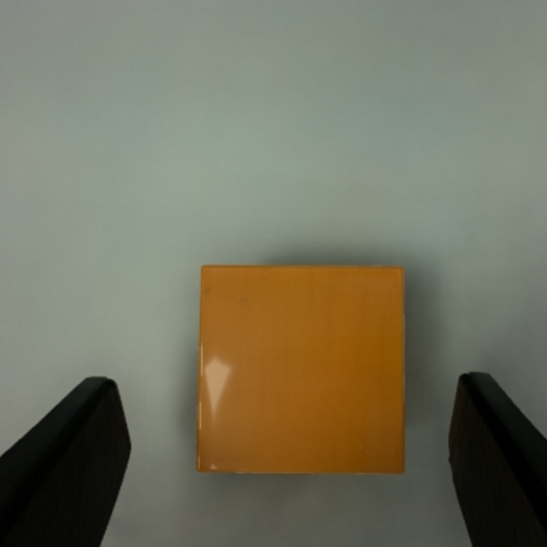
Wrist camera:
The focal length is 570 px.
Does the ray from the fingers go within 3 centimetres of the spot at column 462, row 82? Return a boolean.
False
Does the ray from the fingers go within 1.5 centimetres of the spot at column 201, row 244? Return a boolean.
False
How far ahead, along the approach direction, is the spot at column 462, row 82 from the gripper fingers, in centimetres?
Approximately 7.0 centimetres
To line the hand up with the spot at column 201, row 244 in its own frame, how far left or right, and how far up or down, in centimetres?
Left: 2.5 centimetres, up: 1.4 centimetres
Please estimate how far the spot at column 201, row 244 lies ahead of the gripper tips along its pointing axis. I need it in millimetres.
Approximately 47 millimetres
